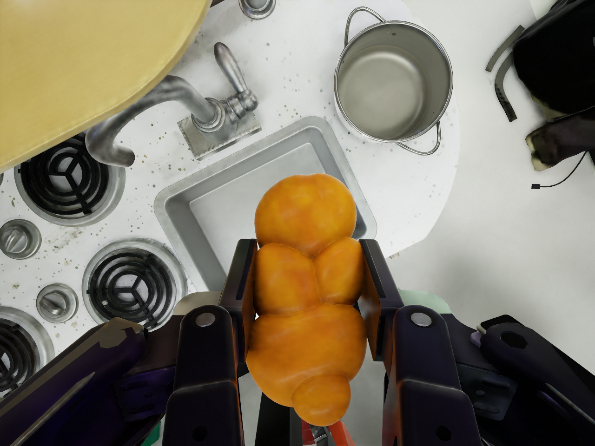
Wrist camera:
Input: Which is nearer to us in this shot, the silver pot located at (393, 105) or the spot at (576, 258)?
Output: silver pot located at (393, 105)
Input: Which is nearer to us in this shot, the hob knob located at (16, 239) or the orange bread located at (291, 258)?
Output: orange bread
Input: Which is nearer to us in this shot, the spot at (16, 253) or the tap lever located at (231, 69)?
Output: tap lever located at (231, 69)
Input: Which is nearer to us in this shot, the spot at (428, 211) or the spot at (117, 364)?
Output: spot at (117, 364)
Input: Which is nearer to us in this shot, the spot at (424, 90) or the spot at (300, 400)?
Output: spot at (300, 400)
